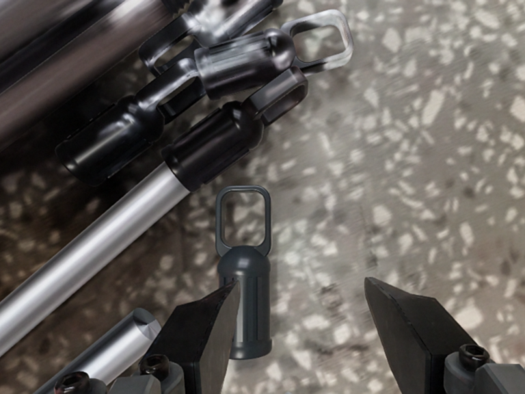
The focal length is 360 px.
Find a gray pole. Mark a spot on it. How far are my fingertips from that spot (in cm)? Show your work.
Where the fingertips would meet: pixel (302, 286), depth ≈ 13.4 cm
Gray pole: pixel (166, 187), depth ≈ 18.1 cm
Forward = object depth - fingertip depth = 18.1 - 13.4 = 4.7 cm
Right of the fingertips ≈ -6.7 cm
Down from the fingertips ≈ -3.8 cm
Straight-line distance = √(forward² + right² + down²) = √(4.7² + (-6.7)² + (-3.8)²) = 9.0 cm
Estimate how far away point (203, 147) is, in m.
0.176
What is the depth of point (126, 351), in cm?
17.3
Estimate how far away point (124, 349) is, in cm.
17.3
